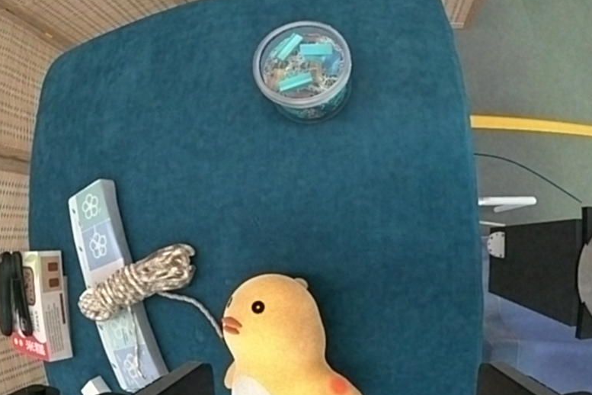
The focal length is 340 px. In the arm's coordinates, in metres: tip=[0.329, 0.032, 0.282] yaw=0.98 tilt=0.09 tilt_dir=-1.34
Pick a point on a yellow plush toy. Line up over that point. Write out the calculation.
Yellow plush toy: at (294, 370)
Where the gripper would land: (359, 284)
Error right in the picture ~ -0.057 m
Error up in the picture ~ -0.069 m
Picture right, in the arm's axes = (cos(yaw), sin(yaw)) = (cos(0.98), sin(0.98)) = (0.557, 0.830)
Picture up, in the arm's axes = (-sin(yaw), cos(yaw)) = (-0.830, 0.557)
Move = error right * picture right + error up * picture up = -0.057 * (0.557, 0.830) + (-0.069) * (-0.830, 0.557) = (0.026, -0.086) m
New position = tip + move = (0.329, 0.032) + (0.026, -0.086) = (0.355, -0.054) m
Length of the move = sqrt(0.026**2 + (-0.086)**2) = 0.090 m
Already lined up (within 0.02 m)? 0.090 >= 0.02, so no
